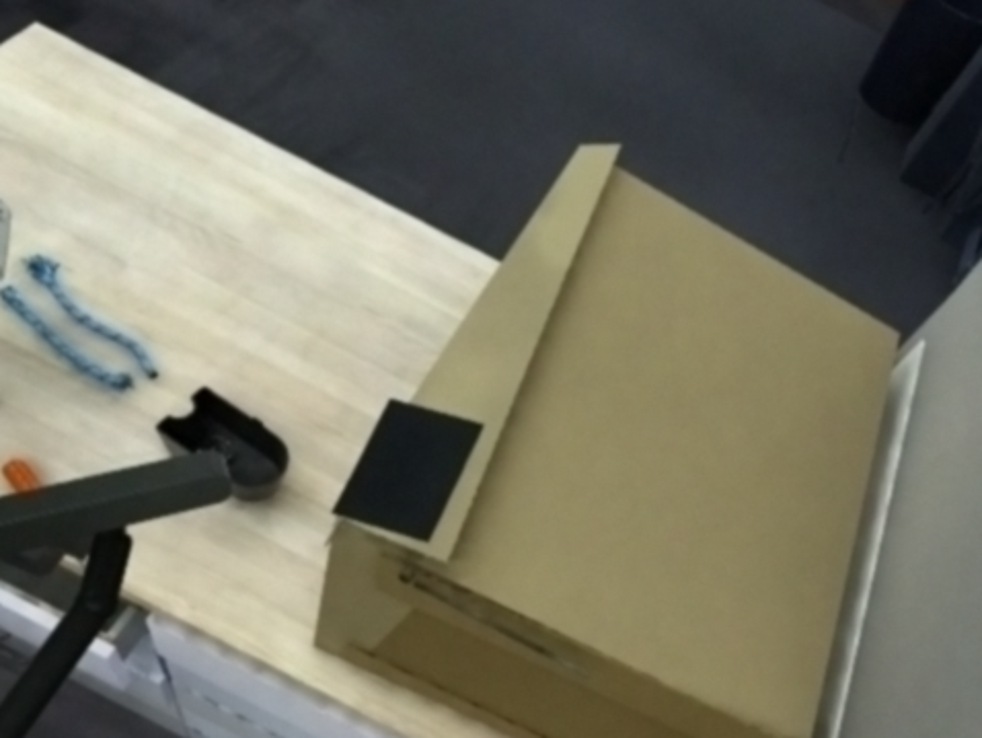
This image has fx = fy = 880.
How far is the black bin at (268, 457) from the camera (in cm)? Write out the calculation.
Real size ≈ 16.2 cm
Edges: (185, 415), (283, 484)
Size in the image = √((283 - 185)² + (484 - 415)²) = 120 px
Distance from the camera = focal length · real size / size in the image = 880 · 16.2 / 120 = 118.8 cm
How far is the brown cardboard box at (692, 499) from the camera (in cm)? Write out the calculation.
Real size ≈ 55.9 cm
Edges: (425, 376), (848, 572)
Size in the image = √((848 - 425)² + (572 - 376)²) = 466 px
Distance from the camera = focal length · real size / size in the image = 880 · 55.9 / 466 = 105.6 cm
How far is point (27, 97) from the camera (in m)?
1.489
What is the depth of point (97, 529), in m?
0.650
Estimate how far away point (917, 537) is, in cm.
102.8
